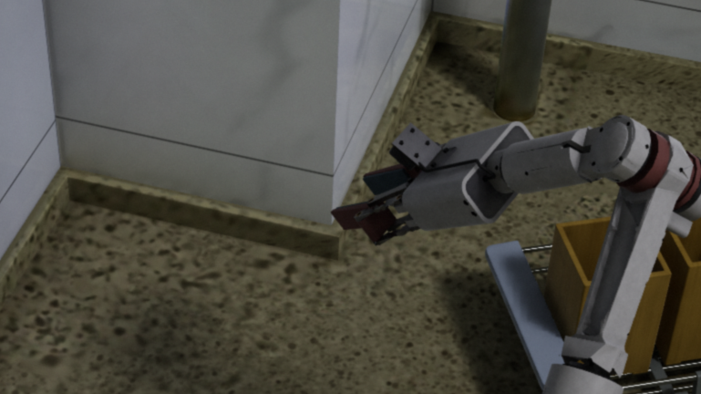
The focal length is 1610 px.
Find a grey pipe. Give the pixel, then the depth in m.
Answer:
(534, 5), 1.819 m

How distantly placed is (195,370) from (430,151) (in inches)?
17.16

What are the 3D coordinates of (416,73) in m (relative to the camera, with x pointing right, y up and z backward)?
(0.080, 0.150, -1.957)

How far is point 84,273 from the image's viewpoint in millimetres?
1717

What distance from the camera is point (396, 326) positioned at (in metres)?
1.68

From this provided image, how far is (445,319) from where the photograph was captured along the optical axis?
1686 mm

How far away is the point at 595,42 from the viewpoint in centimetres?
199.8

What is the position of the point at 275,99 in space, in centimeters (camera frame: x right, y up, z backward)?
(-7.6, 9.9, -164.2)

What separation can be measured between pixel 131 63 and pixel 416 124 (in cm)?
40.4

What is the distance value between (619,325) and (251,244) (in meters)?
0.69

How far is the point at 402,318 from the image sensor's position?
1.69 metres

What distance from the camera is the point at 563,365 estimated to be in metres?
1.13

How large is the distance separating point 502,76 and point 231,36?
422 millimetres

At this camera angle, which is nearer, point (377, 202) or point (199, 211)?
point (377, 202)

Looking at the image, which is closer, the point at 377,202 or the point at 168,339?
the point at 377,202

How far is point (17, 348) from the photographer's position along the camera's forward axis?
163.3 centimetres

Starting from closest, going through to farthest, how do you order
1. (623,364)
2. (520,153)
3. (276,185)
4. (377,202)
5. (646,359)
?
(623,364)
(520,153)
(377,202)
(646,359)
(276,185)

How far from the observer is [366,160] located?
181.6 cm
